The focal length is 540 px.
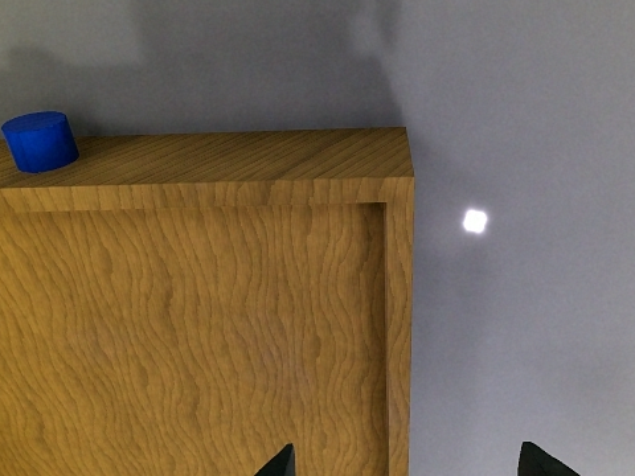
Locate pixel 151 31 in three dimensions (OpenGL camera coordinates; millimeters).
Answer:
(-52, 65, -174)

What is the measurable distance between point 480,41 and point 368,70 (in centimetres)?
3.7

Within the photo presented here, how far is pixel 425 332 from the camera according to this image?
9.18 inches

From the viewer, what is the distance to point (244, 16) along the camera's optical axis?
169 mm

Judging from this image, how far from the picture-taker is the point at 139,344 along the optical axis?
0.242 m

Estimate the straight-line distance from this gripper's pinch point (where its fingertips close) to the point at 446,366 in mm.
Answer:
135

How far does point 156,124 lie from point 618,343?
0.210 meters

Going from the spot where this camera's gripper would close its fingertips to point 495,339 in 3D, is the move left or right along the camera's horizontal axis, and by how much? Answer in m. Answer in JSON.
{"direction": "right", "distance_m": 0.060}

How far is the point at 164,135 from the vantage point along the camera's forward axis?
0.624ft

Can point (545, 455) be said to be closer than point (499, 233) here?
Yes

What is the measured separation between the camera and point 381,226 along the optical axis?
0.658ft

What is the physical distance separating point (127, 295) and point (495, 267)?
0.493 ft

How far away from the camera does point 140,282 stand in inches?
8.78

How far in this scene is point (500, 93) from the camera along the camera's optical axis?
0.572ft

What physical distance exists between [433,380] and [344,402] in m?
0.043

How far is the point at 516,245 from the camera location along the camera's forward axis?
20.6cm

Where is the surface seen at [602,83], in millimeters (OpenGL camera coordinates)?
(93, 51, -170)

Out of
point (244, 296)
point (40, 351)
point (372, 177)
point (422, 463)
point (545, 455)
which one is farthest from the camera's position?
point (422, 463)

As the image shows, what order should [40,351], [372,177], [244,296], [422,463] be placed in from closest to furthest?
[372,177], [244,296], [40,351], [422,463]

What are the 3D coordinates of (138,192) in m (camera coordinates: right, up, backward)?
(-0.051, 0.013, -0.160)

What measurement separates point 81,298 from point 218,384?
71 millimetres

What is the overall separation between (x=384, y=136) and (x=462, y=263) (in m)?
0.067

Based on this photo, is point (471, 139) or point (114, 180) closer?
point (114, 180)

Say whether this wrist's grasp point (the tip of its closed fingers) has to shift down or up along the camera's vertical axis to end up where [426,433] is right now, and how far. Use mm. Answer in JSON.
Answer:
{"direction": "down", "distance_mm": 54}

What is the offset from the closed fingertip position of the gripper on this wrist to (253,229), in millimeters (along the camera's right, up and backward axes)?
(-43, 48, -90)

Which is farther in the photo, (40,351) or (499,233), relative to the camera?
(40,351)

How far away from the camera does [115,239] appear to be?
0.698 feet
